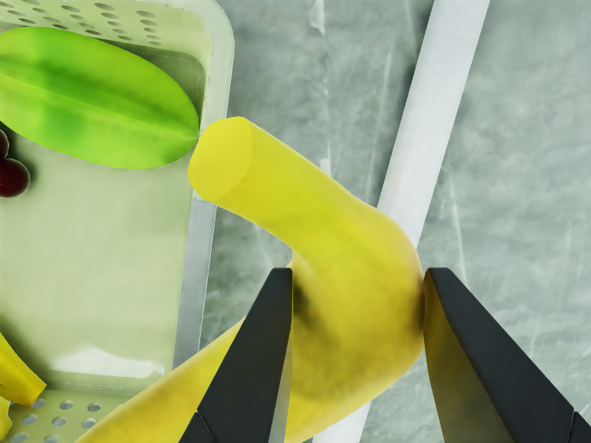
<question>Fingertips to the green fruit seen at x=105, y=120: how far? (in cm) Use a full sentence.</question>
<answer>Distance from the claw tips to the green fruit seen at x=105, y=120 is estimated at 14.9 cm.</answer>
